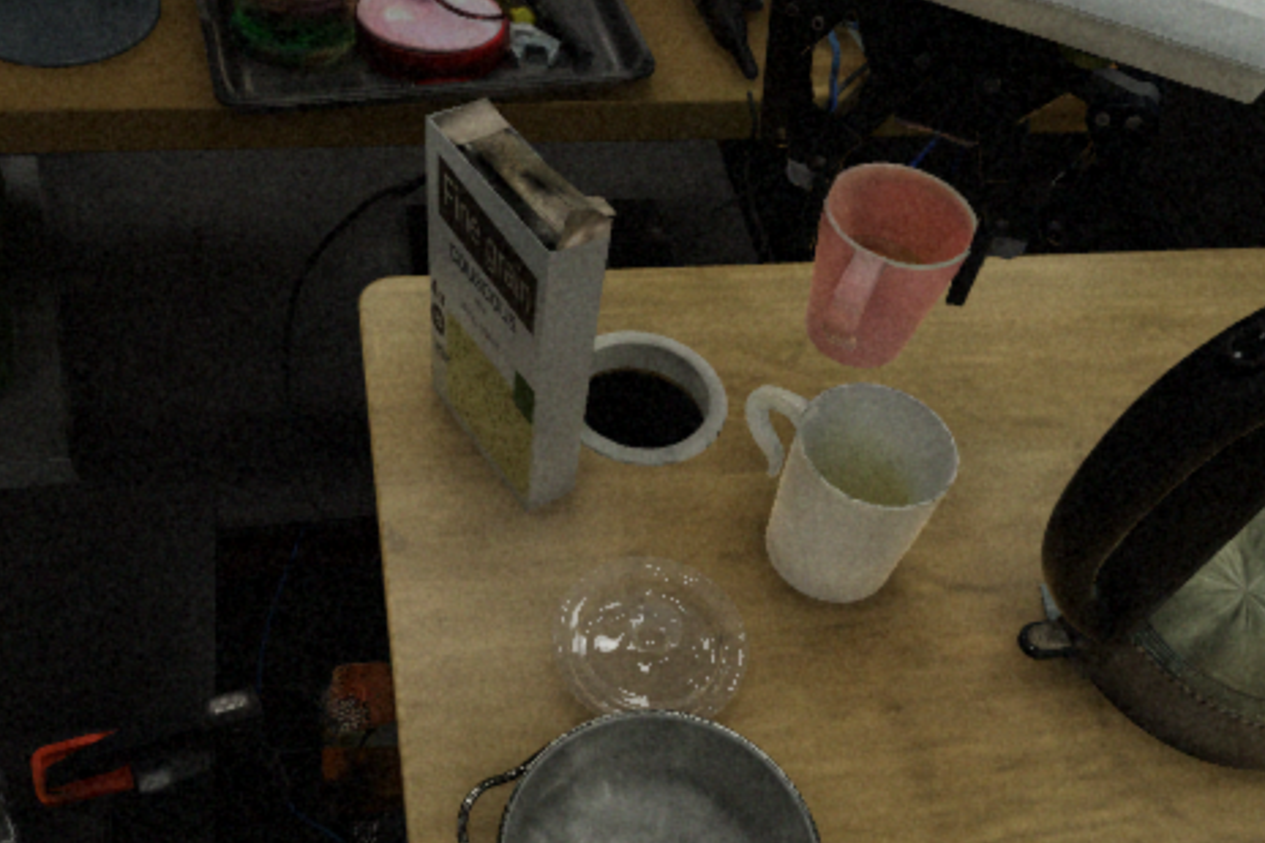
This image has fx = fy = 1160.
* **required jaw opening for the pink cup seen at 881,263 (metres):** 0.055
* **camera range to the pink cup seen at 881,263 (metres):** 0.443
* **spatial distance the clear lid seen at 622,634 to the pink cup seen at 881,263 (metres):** 0.196
